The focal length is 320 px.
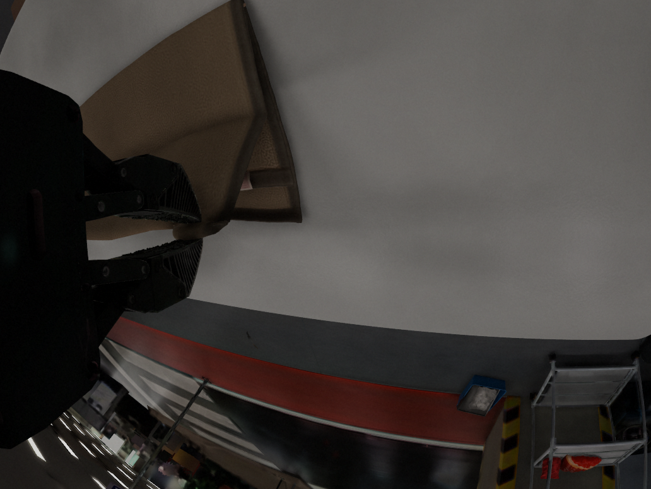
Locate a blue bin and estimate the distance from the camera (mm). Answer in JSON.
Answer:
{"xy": [478, 378], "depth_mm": 1480}

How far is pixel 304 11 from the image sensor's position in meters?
0.190

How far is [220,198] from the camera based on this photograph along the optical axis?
20.1 cm

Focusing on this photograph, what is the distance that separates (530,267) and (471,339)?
4.365 feet

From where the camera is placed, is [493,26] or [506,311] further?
[506,311]

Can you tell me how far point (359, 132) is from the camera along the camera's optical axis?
0.234 meters

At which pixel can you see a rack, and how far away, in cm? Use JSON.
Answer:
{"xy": [581, 380], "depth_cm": 115.5}

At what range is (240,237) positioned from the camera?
1.137 ft

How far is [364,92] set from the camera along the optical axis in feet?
0.702

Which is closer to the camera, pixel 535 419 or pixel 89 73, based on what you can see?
pixel 89 73

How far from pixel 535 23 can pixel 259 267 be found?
354mm

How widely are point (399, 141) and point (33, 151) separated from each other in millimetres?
223

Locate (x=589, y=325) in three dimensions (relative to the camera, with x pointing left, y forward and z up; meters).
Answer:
(-0.272, 0.239, -0.079)

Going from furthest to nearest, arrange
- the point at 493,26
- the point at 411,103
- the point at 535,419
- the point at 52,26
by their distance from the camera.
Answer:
the point at 535,419
the point at 52,26
the point at 411,103
the point at 493,26

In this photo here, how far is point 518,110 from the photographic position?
17.9cm

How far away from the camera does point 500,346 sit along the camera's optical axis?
1.337 meters

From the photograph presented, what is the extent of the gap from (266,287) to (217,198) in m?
0.197

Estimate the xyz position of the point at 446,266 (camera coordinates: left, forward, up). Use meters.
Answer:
(-0.109, 0.271, -0.019)

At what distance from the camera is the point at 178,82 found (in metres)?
0.240
